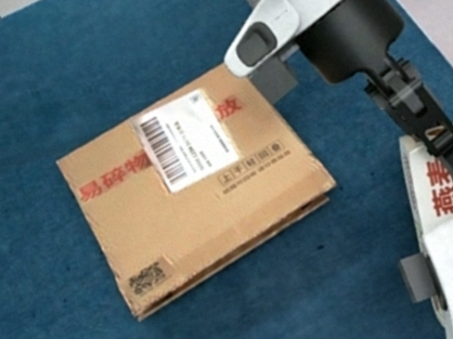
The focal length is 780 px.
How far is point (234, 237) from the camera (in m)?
0.664
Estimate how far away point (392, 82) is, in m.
0.552
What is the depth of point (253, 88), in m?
0.757
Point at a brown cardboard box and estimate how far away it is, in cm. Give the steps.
Position in the image: (222, 178)
Edge pixels: (98, 240), (285, 121)
Apparent size = √((285 − 98)² + (240 − 121)²) = 222 px
Actual size ≈ 19.9 cm
Depth = focal length × actual size ÷ apparent size = 780 × 19.9 ÷ 222 = 69.9 cm
